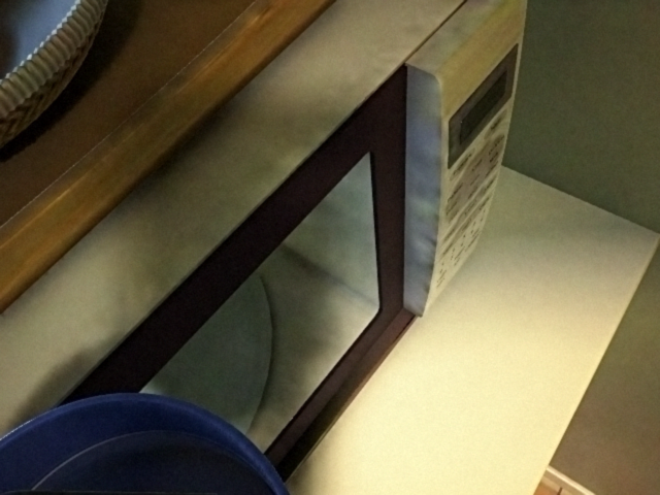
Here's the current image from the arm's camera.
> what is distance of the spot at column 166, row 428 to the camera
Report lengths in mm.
178
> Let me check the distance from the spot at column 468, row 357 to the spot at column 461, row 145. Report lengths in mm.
244
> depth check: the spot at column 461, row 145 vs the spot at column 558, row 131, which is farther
spot at column 558, row 131
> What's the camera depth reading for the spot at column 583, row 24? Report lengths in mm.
457
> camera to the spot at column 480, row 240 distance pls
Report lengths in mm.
590
